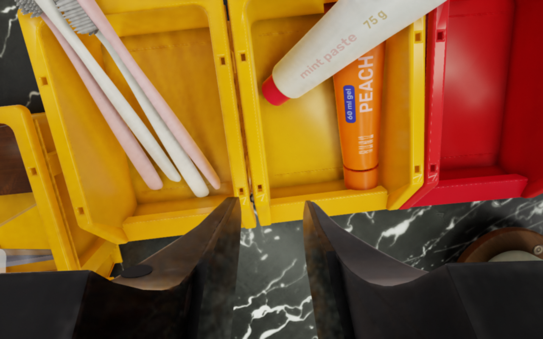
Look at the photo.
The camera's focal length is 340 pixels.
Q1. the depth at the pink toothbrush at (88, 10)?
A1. 0.171 m.

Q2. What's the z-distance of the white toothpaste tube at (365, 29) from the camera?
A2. 0.200 m.

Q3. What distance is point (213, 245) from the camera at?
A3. 0.093 m.

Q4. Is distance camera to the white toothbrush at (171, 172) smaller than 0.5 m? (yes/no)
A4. Yes.

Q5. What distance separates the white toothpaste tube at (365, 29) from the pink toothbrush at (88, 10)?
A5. 0.151 m.

